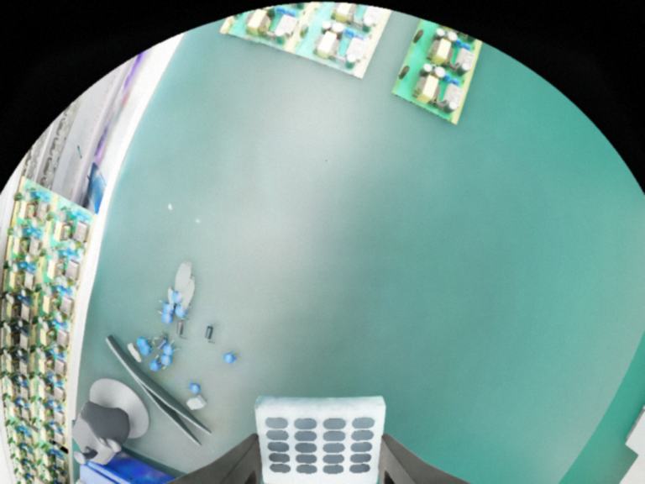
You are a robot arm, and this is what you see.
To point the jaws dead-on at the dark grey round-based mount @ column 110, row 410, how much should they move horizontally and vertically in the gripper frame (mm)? The in-plane displacement from the gripper axis to the dark grey round-based mount @ column 110, row 410 amounts to 149 mm left and 51 mm down.
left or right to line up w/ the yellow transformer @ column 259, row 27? Left.
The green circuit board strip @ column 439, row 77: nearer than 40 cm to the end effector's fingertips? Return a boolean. True
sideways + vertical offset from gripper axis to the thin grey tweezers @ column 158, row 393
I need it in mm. The alignment correction needed for the thin grey tweezers @ column 158, row 393 in the tool frame is 111 mm left and 36 mm down.
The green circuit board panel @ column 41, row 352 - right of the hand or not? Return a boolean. False
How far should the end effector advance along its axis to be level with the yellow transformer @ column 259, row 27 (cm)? Looks like 8.6 cm.
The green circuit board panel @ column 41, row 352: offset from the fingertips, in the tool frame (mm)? It's 231 mm left, 25 mm down and 86 mm forward in the gripper's frame.
